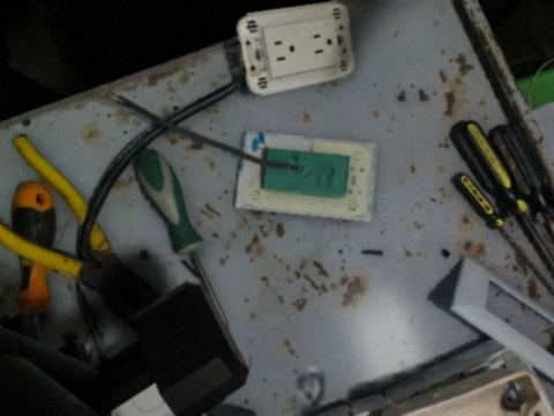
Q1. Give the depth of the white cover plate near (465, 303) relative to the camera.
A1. 0.377 m

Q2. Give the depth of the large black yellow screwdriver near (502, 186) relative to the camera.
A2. 0.420 m

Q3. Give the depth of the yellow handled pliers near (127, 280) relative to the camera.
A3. 0.417 m

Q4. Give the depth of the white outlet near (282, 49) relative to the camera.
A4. 0.409 m

